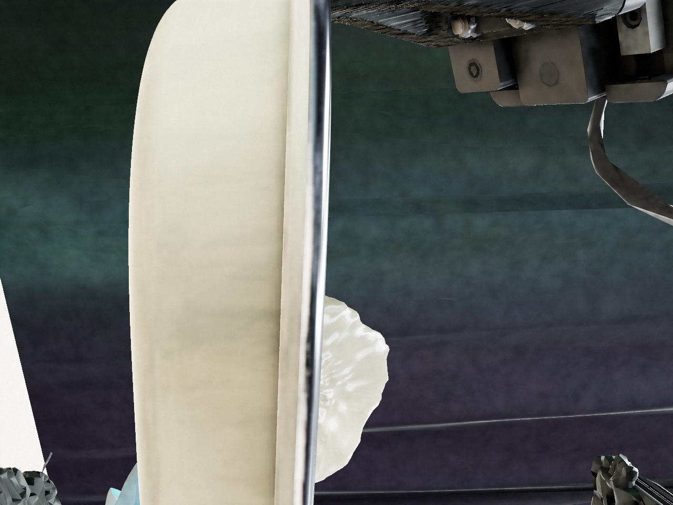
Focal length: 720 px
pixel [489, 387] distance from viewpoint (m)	1.67
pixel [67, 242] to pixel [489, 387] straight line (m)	0.99
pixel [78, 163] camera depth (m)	1.50
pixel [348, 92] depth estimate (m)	1.54
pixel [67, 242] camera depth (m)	1.47
